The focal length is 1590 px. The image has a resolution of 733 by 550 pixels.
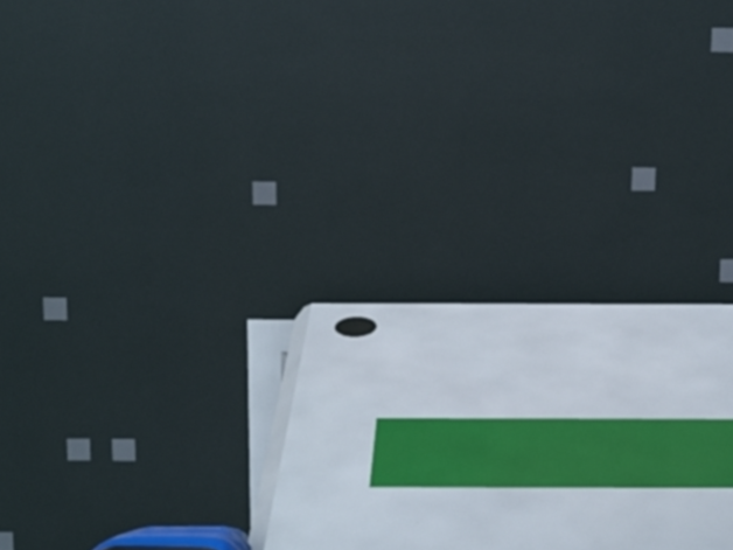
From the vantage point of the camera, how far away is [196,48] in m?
0.171

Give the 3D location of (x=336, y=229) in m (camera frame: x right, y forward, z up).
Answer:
(-0.003, 0.173, 0.005)

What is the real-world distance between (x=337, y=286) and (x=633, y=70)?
0.130 ft

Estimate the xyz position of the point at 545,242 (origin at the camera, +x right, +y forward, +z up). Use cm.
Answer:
(2.0, 17.3, 0.4)

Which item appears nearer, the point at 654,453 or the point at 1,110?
the point at 654,453

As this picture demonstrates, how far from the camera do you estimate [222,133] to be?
0.172 meters

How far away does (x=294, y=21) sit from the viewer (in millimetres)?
169

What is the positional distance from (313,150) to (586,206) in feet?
0.099

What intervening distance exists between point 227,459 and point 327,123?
3.9 cm

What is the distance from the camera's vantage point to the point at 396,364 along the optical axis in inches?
4.96

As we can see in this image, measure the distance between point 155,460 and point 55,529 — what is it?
0.014m

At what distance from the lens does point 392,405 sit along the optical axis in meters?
0.121

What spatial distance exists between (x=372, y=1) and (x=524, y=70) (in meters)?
0.018

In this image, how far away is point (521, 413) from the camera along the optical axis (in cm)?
11.9

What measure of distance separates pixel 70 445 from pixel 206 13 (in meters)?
0.050

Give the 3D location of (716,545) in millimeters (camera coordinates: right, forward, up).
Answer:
(23, 104, -18)

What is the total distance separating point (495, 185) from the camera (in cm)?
17.2

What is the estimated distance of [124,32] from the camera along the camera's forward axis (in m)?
0.171

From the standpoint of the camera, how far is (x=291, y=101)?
171 mm
